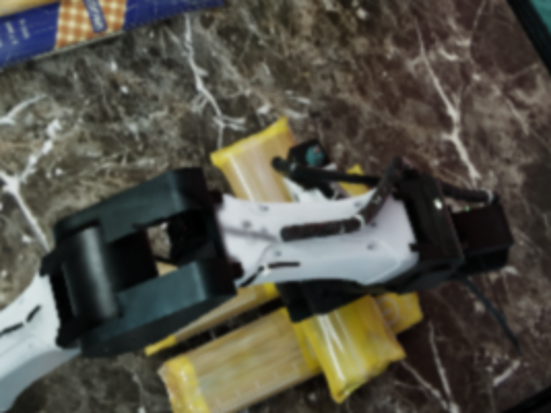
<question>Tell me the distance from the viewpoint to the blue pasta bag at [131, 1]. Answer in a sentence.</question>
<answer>The depth is 1.33 m.</answer>
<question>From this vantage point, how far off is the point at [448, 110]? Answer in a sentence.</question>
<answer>It's roughly 1.40 m from the lens.</answer>
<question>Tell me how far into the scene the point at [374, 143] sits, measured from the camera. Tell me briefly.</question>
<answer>Maybe 1.37 m.</answer>
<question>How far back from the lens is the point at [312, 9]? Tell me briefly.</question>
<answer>About 1.41 m from the camera.</answer>
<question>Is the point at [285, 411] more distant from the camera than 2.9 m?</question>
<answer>No.</answer>
